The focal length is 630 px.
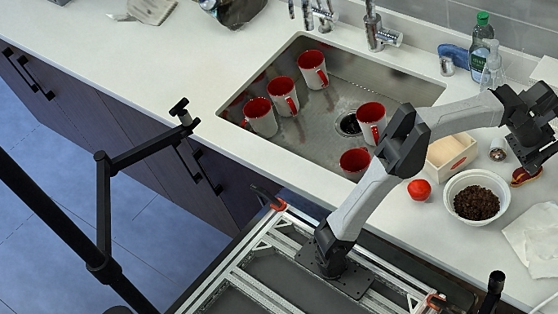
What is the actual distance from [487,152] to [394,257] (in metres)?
0.366

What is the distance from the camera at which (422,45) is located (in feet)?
6.023

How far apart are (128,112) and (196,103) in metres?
0.340

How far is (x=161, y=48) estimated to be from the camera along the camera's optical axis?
2.164 metres

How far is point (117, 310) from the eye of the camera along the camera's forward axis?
591 mm

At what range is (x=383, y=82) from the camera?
6.403 ft

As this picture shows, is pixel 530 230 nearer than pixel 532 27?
Yes

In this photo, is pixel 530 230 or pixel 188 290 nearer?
pixel 530 230

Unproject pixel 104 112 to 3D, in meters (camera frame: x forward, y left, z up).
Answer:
(2.377, 0.617, 0.158)

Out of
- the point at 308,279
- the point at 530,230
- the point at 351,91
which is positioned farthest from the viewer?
the point at 351,91

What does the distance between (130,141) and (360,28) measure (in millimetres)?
994

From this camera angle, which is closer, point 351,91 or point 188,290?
point 188,290

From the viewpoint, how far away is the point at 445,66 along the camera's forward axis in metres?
1.731

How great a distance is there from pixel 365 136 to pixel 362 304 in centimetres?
61.9

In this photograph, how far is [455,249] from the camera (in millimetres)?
1413

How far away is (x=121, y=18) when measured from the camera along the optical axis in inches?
90.66

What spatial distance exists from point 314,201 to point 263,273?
0.229 meters

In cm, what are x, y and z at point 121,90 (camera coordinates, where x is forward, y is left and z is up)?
(207.6, 48.7, 20.8)

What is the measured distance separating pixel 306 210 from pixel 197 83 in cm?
60.5

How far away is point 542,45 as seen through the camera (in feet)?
5.045

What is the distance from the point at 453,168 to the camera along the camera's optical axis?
4.991 feet

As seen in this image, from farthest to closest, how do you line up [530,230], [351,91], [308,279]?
[351,91]
[308,279]
[530,230]

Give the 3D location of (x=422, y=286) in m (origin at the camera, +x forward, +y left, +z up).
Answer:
(1.384, -0.323, -0.292)
